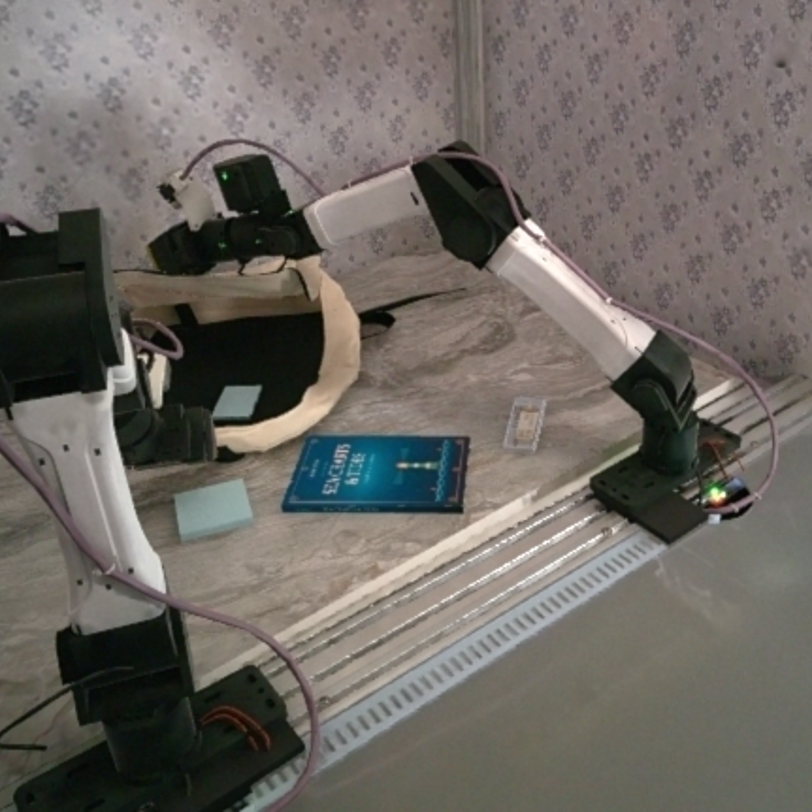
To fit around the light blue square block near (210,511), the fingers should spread 8 centimeters.
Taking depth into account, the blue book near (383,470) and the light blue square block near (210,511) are 20 centimeters apart.
